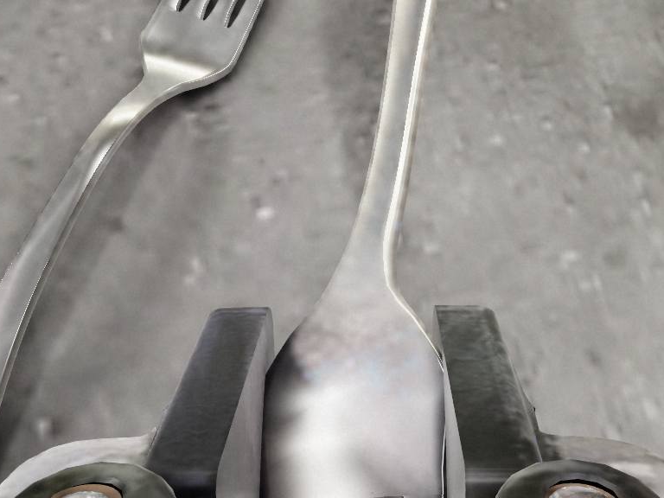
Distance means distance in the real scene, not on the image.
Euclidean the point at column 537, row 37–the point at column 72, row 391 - 5 inches
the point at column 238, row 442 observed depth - 3 inches
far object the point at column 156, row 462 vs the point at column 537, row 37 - the point at column 537, row 37
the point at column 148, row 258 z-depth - 7 inches
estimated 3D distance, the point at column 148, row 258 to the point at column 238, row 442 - 4 inches
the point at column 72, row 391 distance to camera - 7 inches
